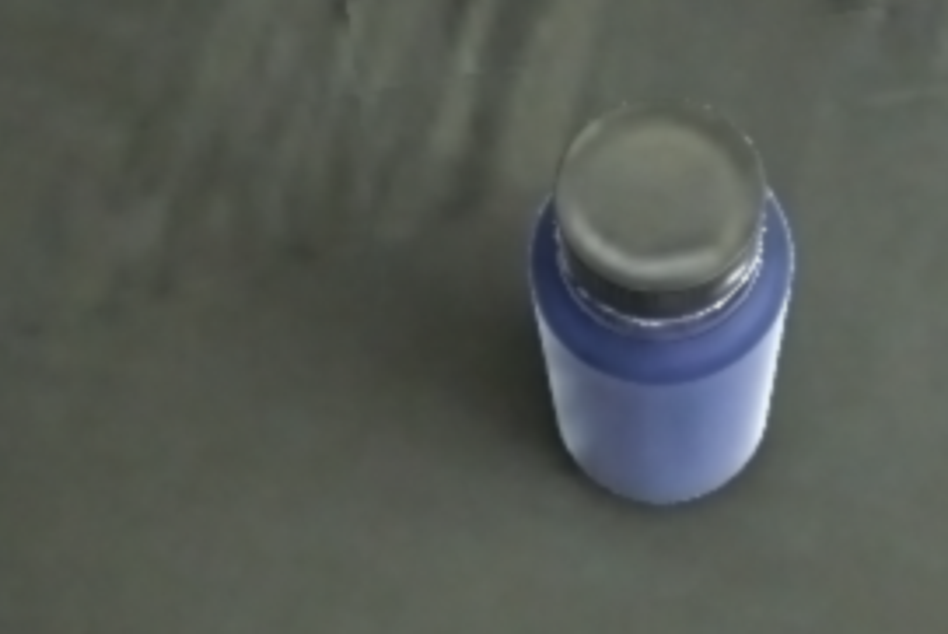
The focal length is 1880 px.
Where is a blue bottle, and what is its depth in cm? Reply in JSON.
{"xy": [638, 225], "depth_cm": 58.9}
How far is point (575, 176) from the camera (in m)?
0.596
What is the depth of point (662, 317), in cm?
60.3
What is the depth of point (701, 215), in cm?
58.8
